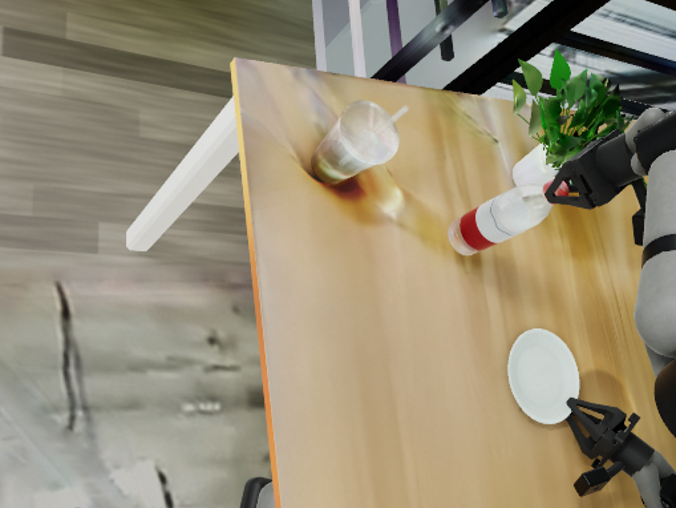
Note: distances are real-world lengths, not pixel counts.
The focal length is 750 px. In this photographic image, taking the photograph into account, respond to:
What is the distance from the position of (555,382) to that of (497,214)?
0.342 meters

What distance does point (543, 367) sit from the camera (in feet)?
3.993

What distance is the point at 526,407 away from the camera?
116.5 centimetres

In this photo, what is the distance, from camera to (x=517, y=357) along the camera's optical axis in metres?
1.193

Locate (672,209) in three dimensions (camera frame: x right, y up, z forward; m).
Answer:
(0.304, 0.040, 0.672)

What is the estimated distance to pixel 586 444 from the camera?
3.852 ft

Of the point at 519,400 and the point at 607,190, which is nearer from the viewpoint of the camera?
the point at 607,190

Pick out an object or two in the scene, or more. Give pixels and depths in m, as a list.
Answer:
- potted plant (595, 112): 1.191 m
- white plate (538, 386): 1.200 m
- water bottle (515, 206): 1.024 m
- clear plastic drink cup (349, 152): 1.011 m

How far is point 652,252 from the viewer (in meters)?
0.655

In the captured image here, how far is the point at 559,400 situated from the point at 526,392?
0.228 ft

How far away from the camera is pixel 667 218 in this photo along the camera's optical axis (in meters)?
0.667

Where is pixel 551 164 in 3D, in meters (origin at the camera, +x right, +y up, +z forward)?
(0.361, 0.151, 1.253)

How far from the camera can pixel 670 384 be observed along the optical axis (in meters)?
0.591

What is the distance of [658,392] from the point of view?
0.605 m

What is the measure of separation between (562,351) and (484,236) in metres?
0.288

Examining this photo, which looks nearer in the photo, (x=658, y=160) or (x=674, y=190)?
(x=674, y=190)

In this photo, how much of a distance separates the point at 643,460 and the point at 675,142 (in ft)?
1.942

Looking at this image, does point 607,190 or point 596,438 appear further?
point 596,438
